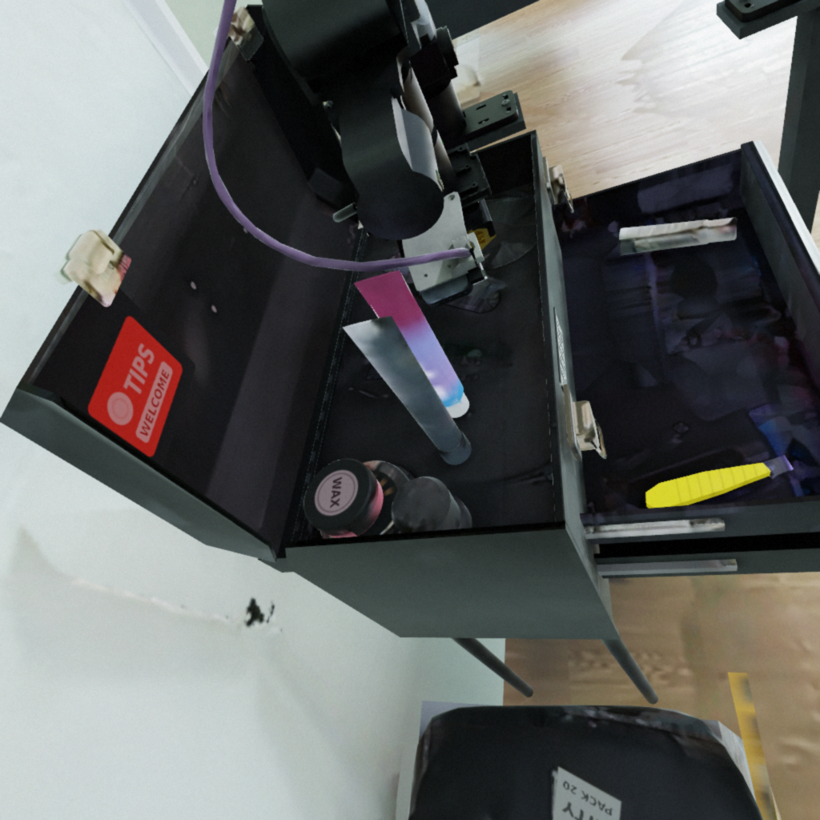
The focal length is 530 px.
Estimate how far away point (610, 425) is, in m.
0.479
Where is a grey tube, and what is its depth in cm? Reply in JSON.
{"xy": [397, 355], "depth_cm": 34.1}
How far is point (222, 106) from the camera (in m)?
0.478
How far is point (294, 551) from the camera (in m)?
0.397
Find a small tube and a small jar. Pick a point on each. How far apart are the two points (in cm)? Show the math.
Small tube: pixel (689, 236), depth ≈ 54.0 cm
Small jar: pixel (335, 503), depth ≈ 40.9 cm
Offset in the image plane ≈ 42.5 cm
Depth offset = 54.0 - 40.9 = 13.1 cm
Straight-line distance = sqrt(offset in the image plane^2 + depth offset^2) = sqrt(42.5^2 + 13.1^2) = 44.5 cm
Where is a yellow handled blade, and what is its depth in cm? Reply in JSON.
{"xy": [716, 485], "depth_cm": 40.5}
